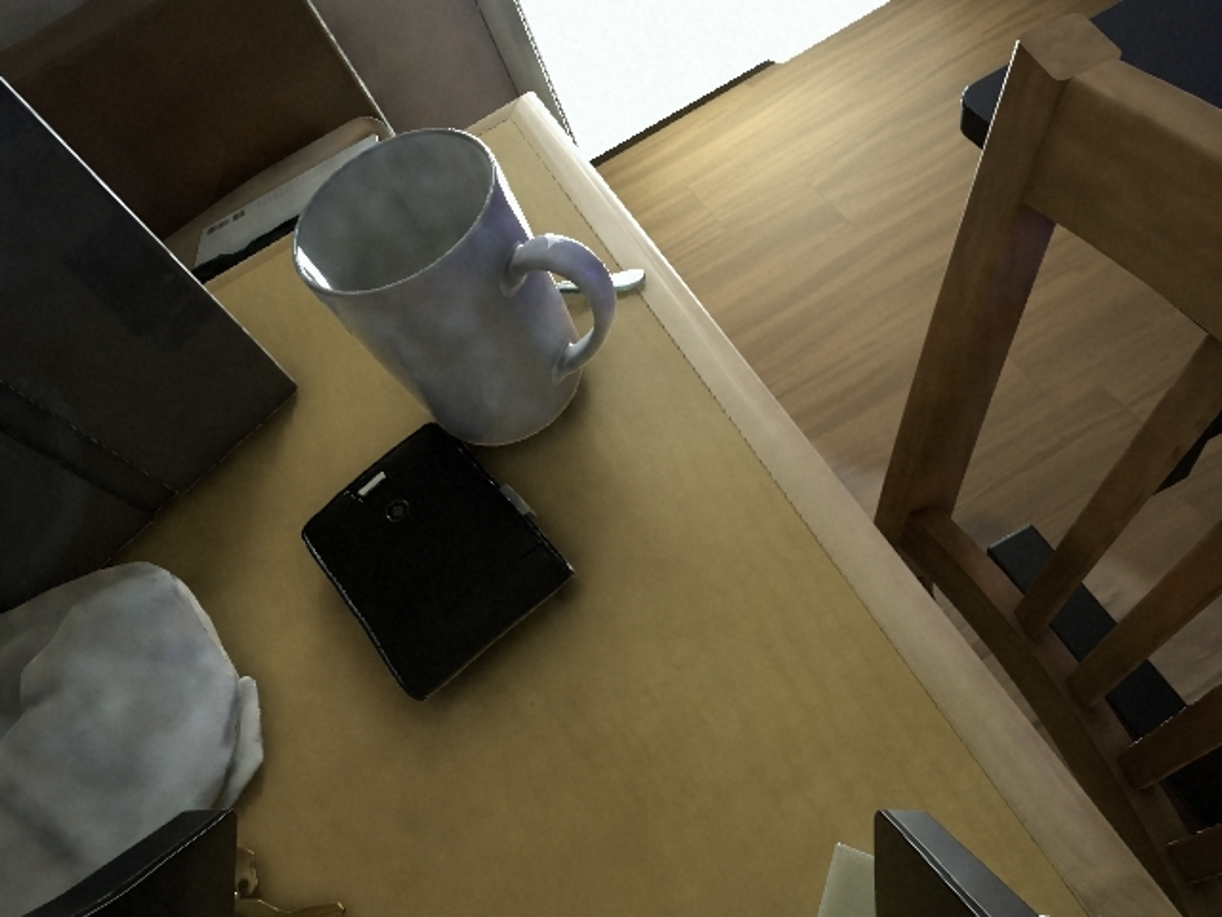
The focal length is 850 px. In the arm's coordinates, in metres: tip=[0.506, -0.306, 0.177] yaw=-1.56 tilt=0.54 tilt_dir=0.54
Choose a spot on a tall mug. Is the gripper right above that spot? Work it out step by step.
Tall mug: pixel (434, 258)
Spot straight below the gripper: (752, 914)
Offset right in the picture ~ -0.118 m
Offset up in the picture ~ 0.274 m
Picture right, in the arm's axes = (cos(yaw), sin(yaw)) = (cos(-1.56), sin(-1.56)) = (0.011, -1.000)
Picture up, in the arm's axes = (-sin(yaw), cos(yaw)) = (1.000, 0.011)
Move = offset right * picture right + offset up * picture up = -0.118 * (0.011, -1.000) + 0.274 * (1.000, 0.011) = (0.273, 0.121) m
New position = tip + move = (0.506, -0.306) + (0.273, 0.121) = (0.779, -0.185) m
Length of the move = sqrt(0.273**2 + 0.121**2) = 0.299 m
Lined up (within 0.02 m)? 0.299 >= 0.02, so no
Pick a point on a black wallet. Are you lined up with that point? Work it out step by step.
Black wallet: pixel (447, 558)
Spot straight below the gripper: (752, 914)
Offset right in the picture ~ -0.114 m
Offset up in the picture ~ 0.133 m
Picture right, in the arm's axes = (cos(yaw), sin(yaw)) = (cos(-1.56), sin(-1.56)) = (0.011, -1.000)
Picture up, in the arm's axes = (-sin(yaw), cos(yaw)) = (1.000, 0.011)
Move = offset right * picture right + offset up * picture up = -0.114 * (0.011, -1.000) + 0.133 * (1.000, 0.011) = (0.132, 0.115) m
New position = tip + move = (0.506, -0.306) + (0.132, 0.115) = (0.638, -0.191) m
Length of the move = sqrt(0.132**2 + 0.115**2) = 0.175 m
Lined up (within 0.02 m)? 0.175 >= 0.02, so no
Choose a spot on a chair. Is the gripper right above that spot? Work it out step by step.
Chair: pixel (1125, 157)
Spot straight below the gripper: (752, 914)
Offset right in the picture ~ 0.162 m
Offset up in the picture ~ 0.227 m
Picture right, in the arm's axes = (cos(yaw), sin(yaw)) = (cos(-1.56), sin(-1.56)) = (0.011, -1.000)
Picture up, in the arm's axes = (-sin(yaw), cos(yaw)) = (1.000, 0.011)
Move = offset right * picture right + offset up * picture up = 0.162 * (0.011, -1.000) + 0.227 * (1.000, 0.011) = (0.229, -0.160) m
New position = tip + move = (0.506, -0.306) + (0.229, -0.160) = (0.735, -0.466) m
Length of the move = sqrt(0.229**2 + (-0.160)**2) = 0.279 m
Lined up (within 0.02 m)? 0.279 >= 0.02, so no
